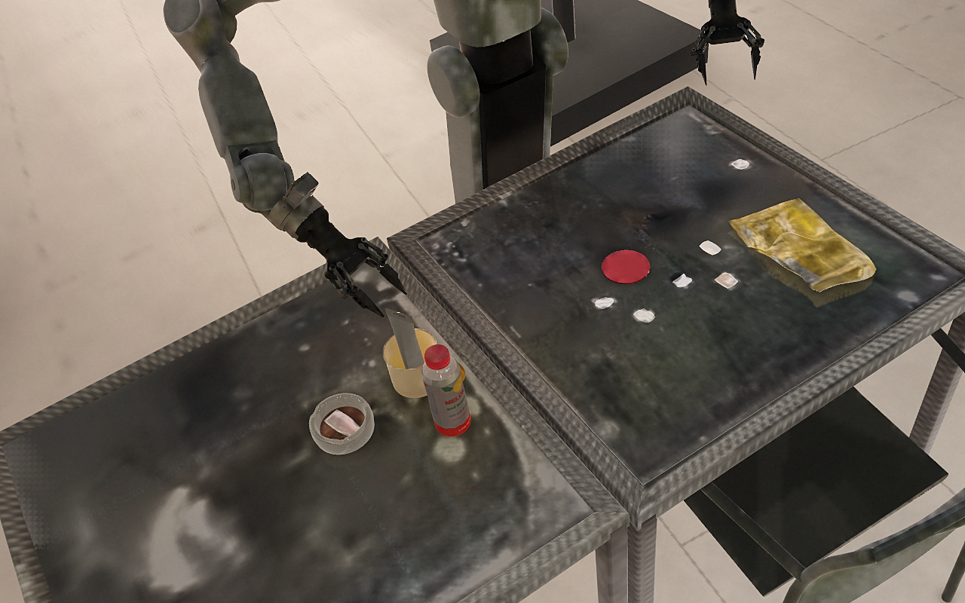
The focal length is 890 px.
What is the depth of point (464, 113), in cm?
178.4
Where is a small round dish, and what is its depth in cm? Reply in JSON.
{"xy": [347, 444], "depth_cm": 143.0}
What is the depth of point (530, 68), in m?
1.81
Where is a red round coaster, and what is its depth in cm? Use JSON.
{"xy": [614, 266], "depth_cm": 168.1}
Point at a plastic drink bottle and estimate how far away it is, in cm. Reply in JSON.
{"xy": [451, 417], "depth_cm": 140.5}
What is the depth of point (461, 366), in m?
1.47
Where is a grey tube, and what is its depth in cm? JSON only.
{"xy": [405, 329], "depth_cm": 144.1}
